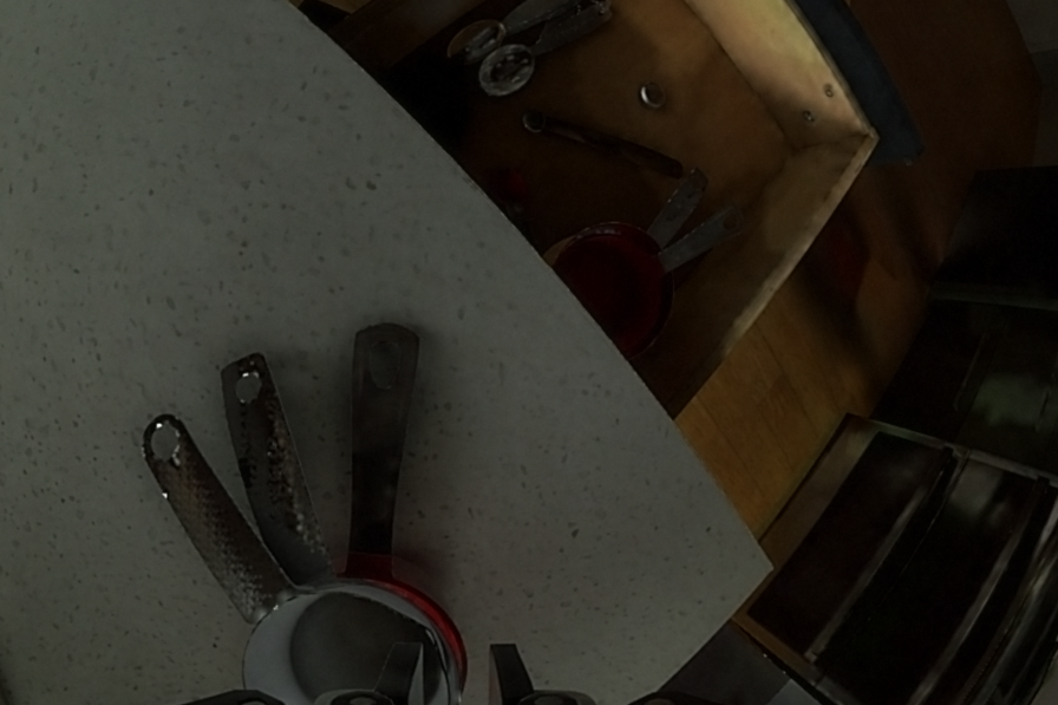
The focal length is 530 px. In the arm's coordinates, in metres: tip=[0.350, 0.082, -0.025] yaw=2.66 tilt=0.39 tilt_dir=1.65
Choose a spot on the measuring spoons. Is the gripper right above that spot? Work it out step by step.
Measuring spoons: pixel (555, 1)
Where the gripper would land: (439, 627)
Offset right in the picture ≈ 0.112 m
Offset up in the picture ≈ 0.307 m
Picture right, in the arm's axes = (cos(yaw), sin(yaw)) = (cos(2.66), sin(2.66)) = (-0.886, 0.463)
Picture up, in the arm's axes = (-sin(yaw), cos(yaw)) = (-0.463, -0.886)
Move = offset right × picture right + offset up × picture up = 0.112 × (-0.886, 0.463) + 0.307 × (-0.463, -0.886) = (-0.241, -0.220) m
Goal = tip + move = (0.350, 0.082) + (-0.241, -0.220) = (0.109, -0.138) m
Distance to move = √((-0.241)² + (-0.220)²) = 0.326 m
Lined up (within 0.02 m)? 0.326 ≥ 0.02, so no
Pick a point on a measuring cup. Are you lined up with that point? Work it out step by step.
Measuring cup: pixel (369, 540)
Where the gripper would land: (439, 627)
Offset right in the picture ≈ -0.019 m
Offset up in the picture ≈ 0.026 m
Picture right, in the arm's axes = (cos(yaw), sin(yaw)) = (cos(2.66), sin(2.66)) = (-0.886, 0.463)
Picture up, in the arm's axes = (-sin(yaw), cos(yaw)) = (-0.463, -0.886)
Move = offset right × picture right + offset up × picture up = -0.019 × (-0.886, 0.463) + 0.026 × (-0.463, -0.886) = (0.005, -0.032) m
Goal = tip + move = (0.350, 0.082) + (0.005, -0.032) = (0.355, 0.050) m
Distance to move = √(0.005² + (-0.032)²) = 0.032 m
Lined up (within 0.02 m)? 0.032 ≥ 0.02, so no
